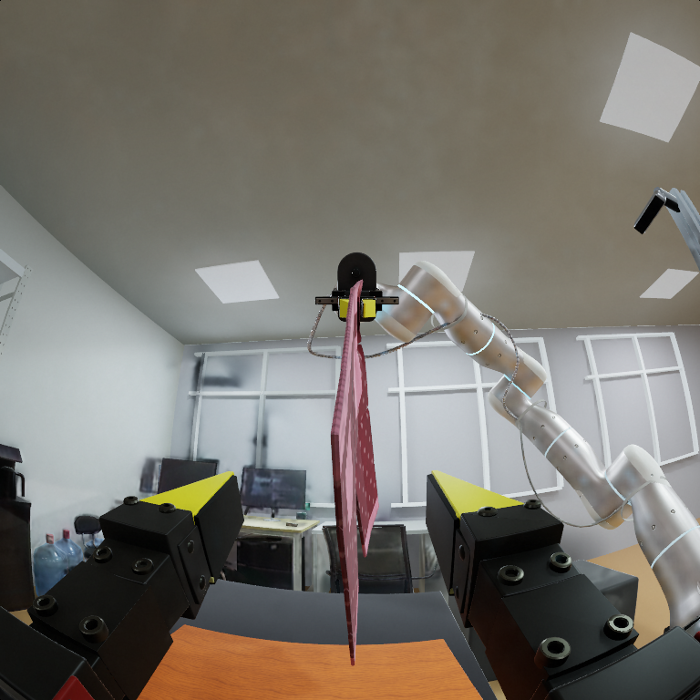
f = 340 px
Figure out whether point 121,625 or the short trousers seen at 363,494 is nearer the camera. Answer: Point 121,625.
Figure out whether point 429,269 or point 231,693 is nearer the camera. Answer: Point 231,693.
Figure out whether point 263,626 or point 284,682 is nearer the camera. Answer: Point 284,682.
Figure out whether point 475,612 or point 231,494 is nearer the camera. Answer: Point 475,612.
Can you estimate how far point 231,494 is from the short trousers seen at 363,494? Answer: Around 34.9 centimeters.
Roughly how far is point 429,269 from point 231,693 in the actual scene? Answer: Around 76.6 centimeters.
